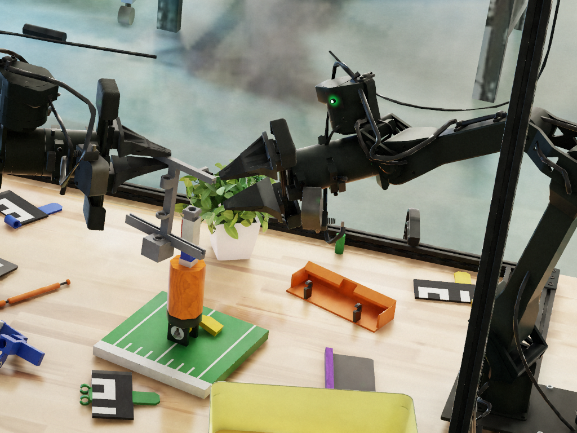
> Say the depth of the black rectangular board located at 456,294.
About 7.4 feet.
> Say the depth of the surface at 392,387.
About 6.7 feet.
> Say the depth of the surface at 518,265.
About 6.1 feet.
